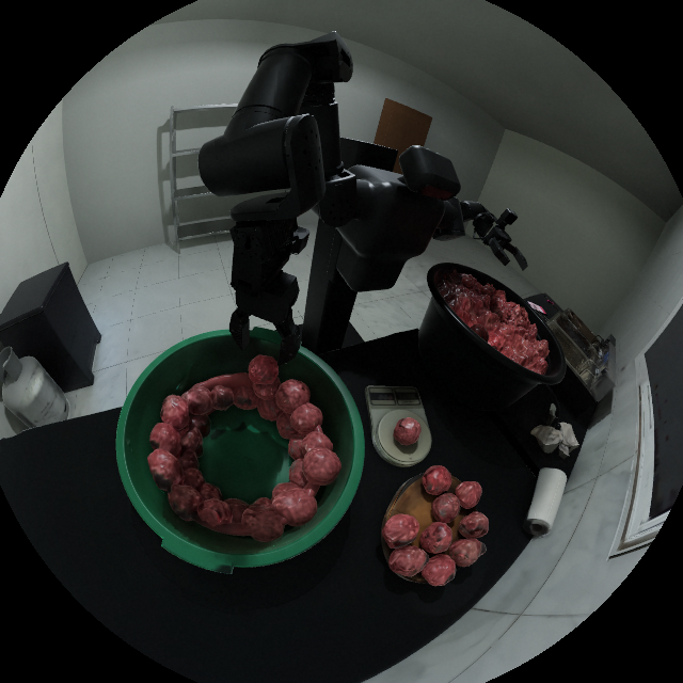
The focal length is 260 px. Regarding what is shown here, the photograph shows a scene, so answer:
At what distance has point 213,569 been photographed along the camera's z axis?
0.711 feet

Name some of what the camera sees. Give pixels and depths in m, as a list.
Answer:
- large black bowl [485, 371]: 0.578 m
- white kitchen scale [381, 400]: 0.633 m
- meatball [266, 367]: 0.486 m

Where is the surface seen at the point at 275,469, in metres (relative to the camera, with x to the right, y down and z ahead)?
(-0.139, 0.270, 0.482)

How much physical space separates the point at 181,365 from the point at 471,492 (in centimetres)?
66.3

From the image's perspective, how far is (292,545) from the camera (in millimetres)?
272

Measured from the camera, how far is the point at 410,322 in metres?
2.201

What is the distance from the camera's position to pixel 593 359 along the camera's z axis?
0.854m

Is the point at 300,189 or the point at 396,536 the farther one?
the point at 396,536

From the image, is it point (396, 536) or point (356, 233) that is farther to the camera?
point (356, 233)

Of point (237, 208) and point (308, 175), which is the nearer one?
point (308, 175)

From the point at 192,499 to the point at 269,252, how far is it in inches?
16.35

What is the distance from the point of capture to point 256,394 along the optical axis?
52.4 centimetres

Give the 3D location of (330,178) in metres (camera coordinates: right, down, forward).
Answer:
(-0.022, -0.316, 0.426)

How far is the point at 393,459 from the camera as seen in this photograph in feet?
1.721

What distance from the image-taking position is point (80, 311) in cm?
110.0

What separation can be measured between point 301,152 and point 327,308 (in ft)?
2.768

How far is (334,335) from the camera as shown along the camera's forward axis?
3.863ft

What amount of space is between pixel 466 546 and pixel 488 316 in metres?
0.673
